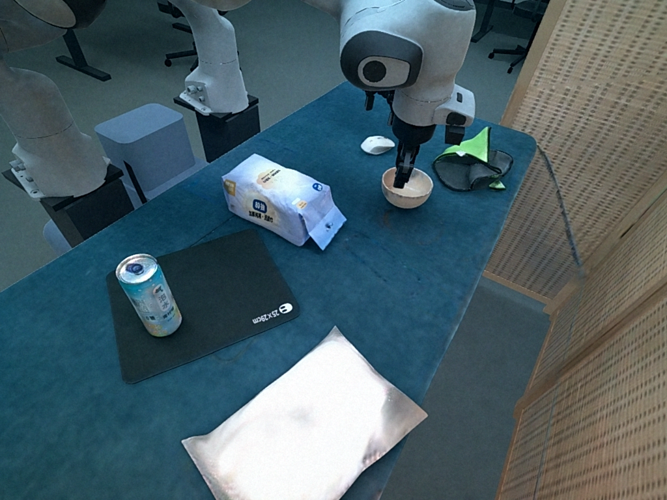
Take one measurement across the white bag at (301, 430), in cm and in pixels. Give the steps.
Physical span: about 16.5 cm
Edges: (268, 386), (346, 490)
Apparent span = sqrt((346 - 268)^2 + (490 - 386)^2) = 130 px
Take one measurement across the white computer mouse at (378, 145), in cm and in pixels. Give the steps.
Physical span: about 9.6 cm
Edges: (361, 145), (394, 145)
Apparent span = 394 - 361 = 33 px
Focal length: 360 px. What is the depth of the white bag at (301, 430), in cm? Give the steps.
Distance from the camera = focal length * physical span / apparent span = 360 * 16.5 / 130 = 45.7 cm
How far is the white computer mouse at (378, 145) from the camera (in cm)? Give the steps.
Distance from the camera = focal length * physical span / apparent span = 360 * 9.6 / 33 = 104.7 cm
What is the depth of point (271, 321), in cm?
63.4
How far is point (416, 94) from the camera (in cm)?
54.0
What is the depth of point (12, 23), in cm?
58.9
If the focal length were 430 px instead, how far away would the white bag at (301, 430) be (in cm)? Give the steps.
Distance from the camera = focal length * physical span / apparent span = 430 * 16.5 / 130 = 54.6 cm
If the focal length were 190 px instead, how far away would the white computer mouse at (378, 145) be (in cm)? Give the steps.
Distance from the camera = focal length * physical span / apparent span = 190 * 9.6 / 33 = 55.3 cm
